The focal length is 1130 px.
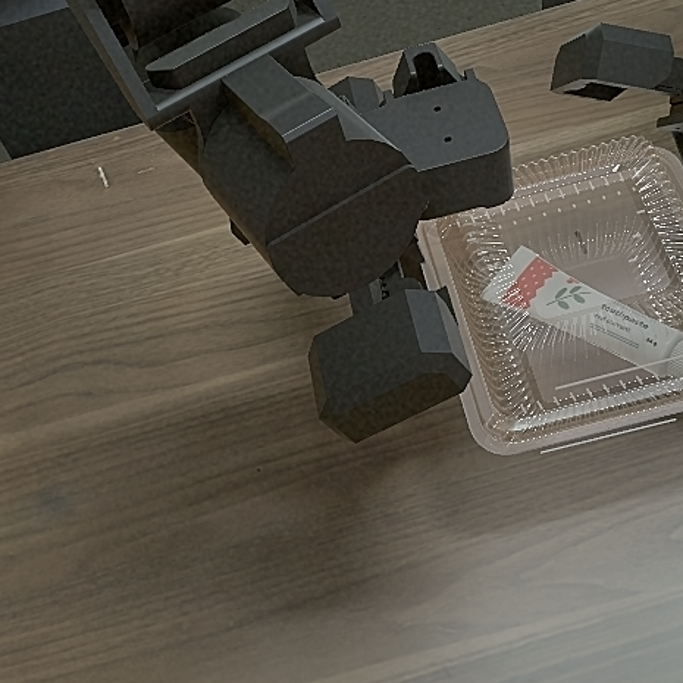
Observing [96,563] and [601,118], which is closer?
[96,563]

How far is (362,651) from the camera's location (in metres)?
0.52

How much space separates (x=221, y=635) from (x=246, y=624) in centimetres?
1.3

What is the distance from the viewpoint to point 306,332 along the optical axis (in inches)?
24.51

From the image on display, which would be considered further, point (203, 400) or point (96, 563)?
point (203, 400)

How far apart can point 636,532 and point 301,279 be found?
24.2 centimetres

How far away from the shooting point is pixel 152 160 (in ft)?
2.36

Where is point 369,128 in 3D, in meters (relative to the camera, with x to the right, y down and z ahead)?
(0.009, -0.069, 0.366)

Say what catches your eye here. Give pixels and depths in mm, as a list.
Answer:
- clear clamshell container (530, 273): 509 mm

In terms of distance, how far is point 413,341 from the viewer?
43.9 cm

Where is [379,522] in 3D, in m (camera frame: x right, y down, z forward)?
(0.018, 0.088, 0.553)

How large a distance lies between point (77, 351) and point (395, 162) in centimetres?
33.2

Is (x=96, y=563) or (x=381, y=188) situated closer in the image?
(x=381, y=188)

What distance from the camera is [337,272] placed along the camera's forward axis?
376mm

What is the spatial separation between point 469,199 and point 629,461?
6.54 inches

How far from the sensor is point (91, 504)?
23.08 inches

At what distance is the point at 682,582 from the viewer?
1.678 ft

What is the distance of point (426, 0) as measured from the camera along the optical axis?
2.06 meters
